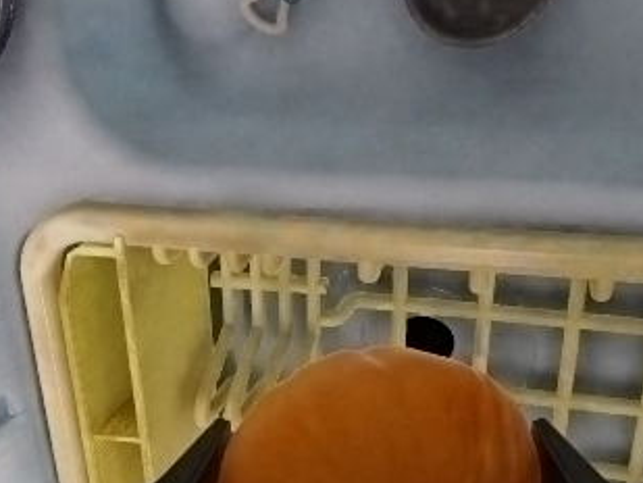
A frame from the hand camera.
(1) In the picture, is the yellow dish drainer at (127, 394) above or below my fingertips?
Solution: Above.
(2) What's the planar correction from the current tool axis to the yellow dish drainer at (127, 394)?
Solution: Left by 70 millimeters / down by 12 millimeters.
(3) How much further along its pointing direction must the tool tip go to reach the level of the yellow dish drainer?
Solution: 61 millimeters.
